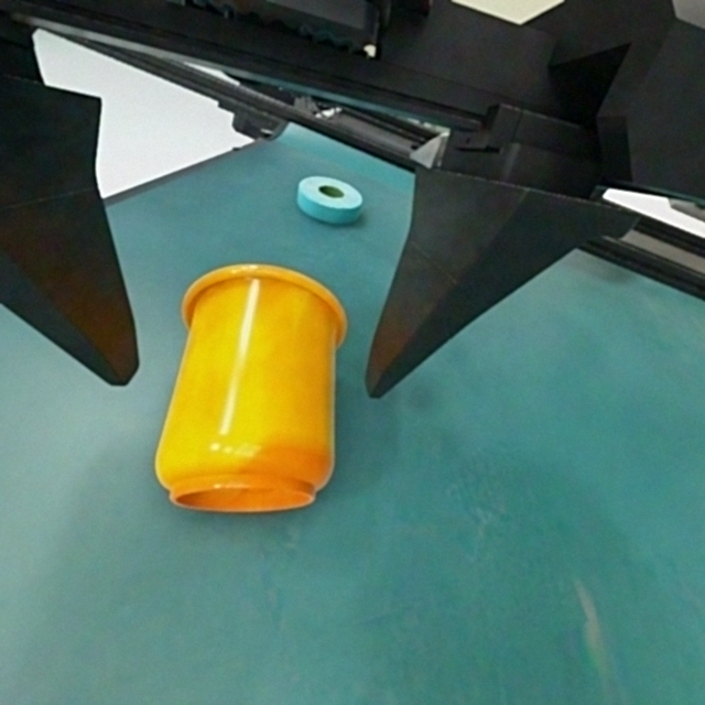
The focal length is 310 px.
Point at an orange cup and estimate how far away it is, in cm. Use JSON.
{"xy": [256, 403], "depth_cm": 7.8}
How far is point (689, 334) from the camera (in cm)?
27.3
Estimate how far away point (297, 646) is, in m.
0.089
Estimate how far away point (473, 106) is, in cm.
6.6
